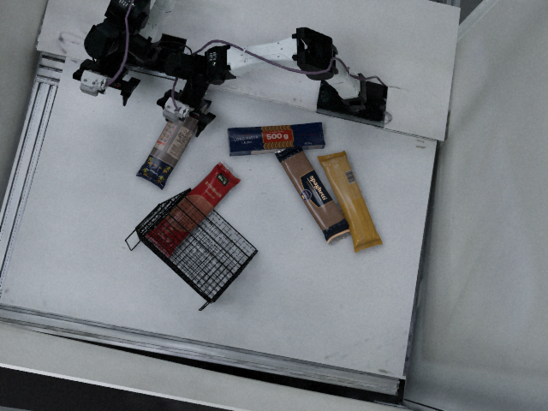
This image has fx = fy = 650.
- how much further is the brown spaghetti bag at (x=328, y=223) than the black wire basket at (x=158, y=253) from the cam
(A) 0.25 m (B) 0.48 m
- (A)
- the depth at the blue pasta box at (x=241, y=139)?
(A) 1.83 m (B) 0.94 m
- (A)
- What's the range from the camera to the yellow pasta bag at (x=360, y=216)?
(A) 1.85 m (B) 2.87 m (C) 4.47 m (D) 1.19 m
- (A)
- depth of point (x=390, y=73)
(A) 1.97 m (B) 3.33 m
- (A)
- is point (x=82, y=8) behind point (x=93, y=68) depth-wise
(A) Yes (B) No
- (A)
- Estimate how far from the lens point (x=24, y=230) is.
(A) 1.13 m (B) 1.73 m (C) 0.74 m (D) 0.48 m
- (B)
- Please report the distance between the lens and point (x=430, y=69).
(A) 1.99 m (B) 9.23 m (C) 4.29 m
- (A)
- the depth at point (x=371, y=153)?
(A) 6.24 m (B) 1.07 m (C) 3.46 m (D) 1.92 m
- (D)
